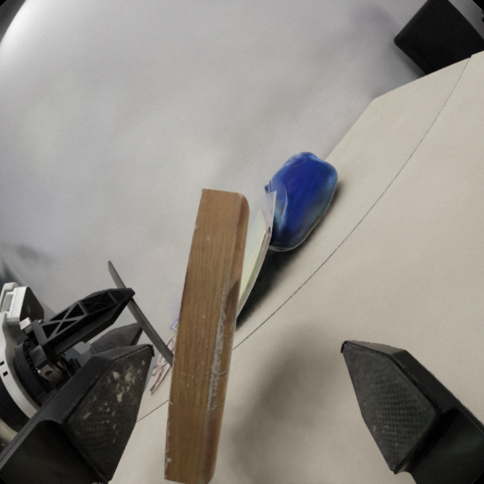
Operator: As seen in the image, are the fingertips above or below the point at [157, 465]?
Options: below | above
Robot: above
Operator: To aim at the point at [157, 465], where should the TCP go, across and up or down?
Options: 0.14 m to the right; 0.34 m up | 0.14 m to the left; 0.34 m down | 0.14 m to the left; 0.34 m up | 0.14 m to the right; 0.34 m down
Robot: 0.14 m to the left; 0.34 m down
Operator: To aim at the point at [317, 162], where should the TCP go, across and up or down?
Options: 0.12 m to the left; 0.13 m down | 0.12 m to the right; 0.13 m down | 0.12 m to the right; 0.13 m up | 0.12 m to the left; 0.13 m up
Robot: 0.12 m to the right; 0.13 m up
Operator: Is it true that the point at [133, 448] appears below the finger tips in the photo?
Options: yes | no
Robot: yes
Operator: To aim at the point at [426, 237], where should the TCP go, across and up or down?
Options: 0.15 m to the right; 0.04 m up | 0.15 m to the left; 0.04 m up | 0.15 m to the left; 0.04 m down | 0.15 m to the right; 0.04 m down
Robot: 0.15 m to the right; 0.04 m up
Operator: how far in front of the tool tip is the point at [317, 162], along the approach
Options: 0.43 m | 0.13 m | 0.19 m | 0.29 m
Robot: 0.29 m
